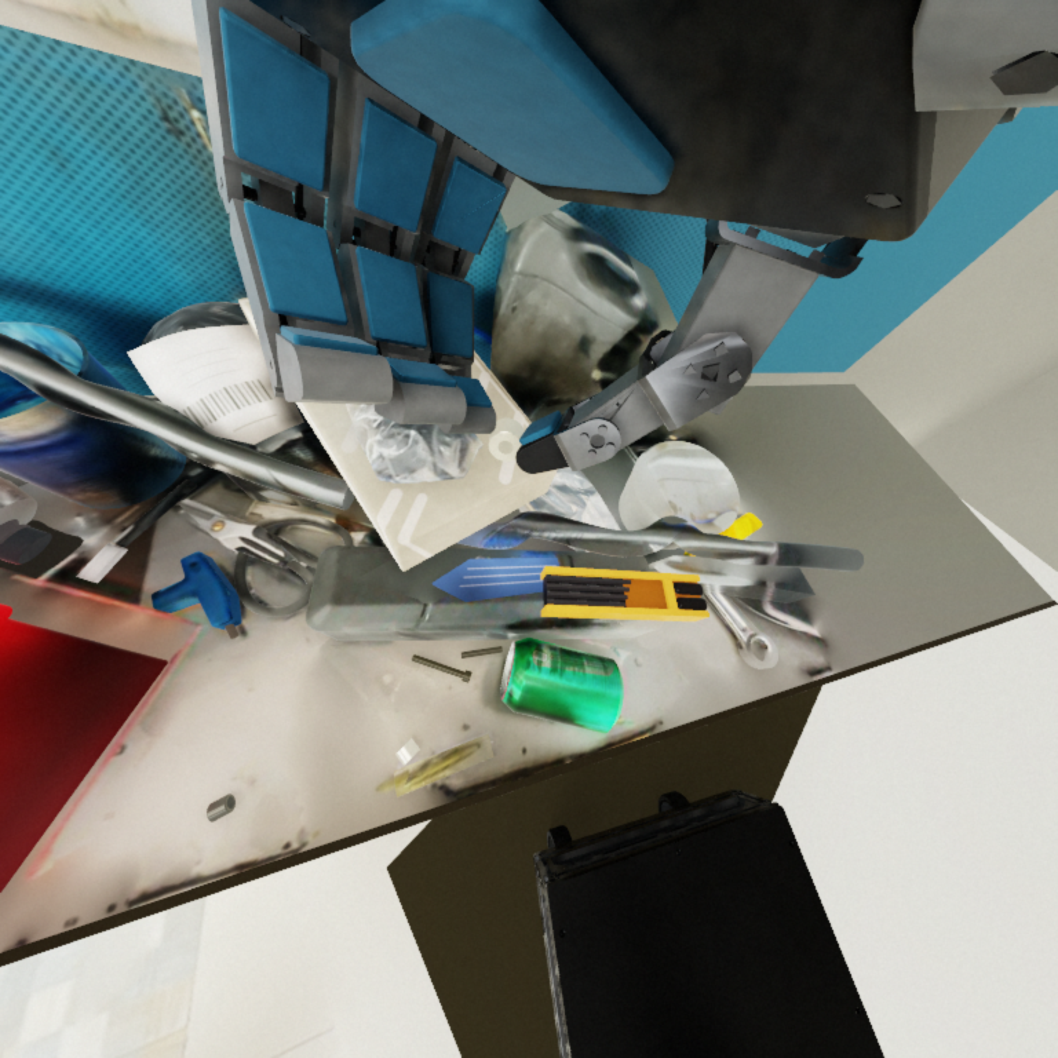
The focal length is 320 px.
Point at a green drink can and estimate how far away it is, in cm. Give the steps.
Position in the image: (587, 706)
Endpoints: (504, 670), (622, 700)
Apparent size = sqrt((622 - 504)**2 + (700 - 670)**2) = 122 px
Real size ~ 10.8 cm
Distance from the camera = focal length * real size / apparent size = 320 * 10.8 / 122 = 28.3 cm
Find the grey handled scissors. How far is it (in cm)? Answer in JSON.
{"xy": [256, 544], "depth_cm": 31.9}
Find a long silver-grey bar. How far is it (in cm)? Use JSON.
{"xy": [90, 393], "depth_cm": 22.9}
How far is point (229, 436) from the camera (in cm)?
26.2
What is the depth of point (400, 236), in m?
0.132
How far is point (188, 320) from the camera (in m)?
0.277
